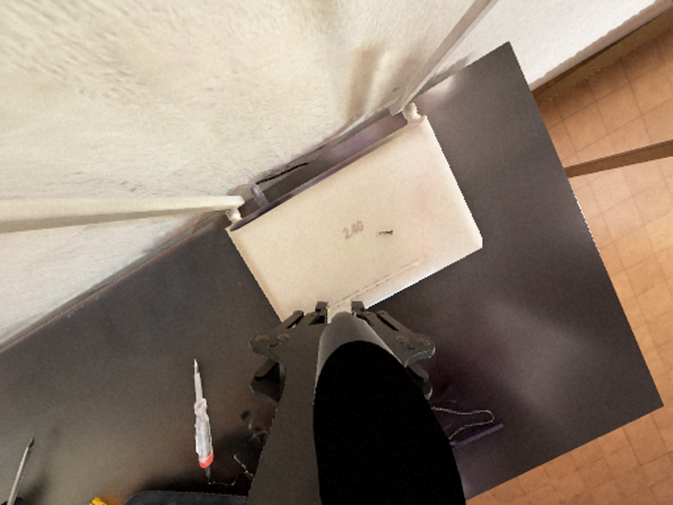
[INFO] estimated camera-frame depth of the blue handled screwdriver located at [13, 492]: 24.0 cm
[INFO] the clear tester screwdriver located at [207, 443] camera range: 23.7 cm
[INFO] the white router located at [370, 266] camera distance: 18.5 cm
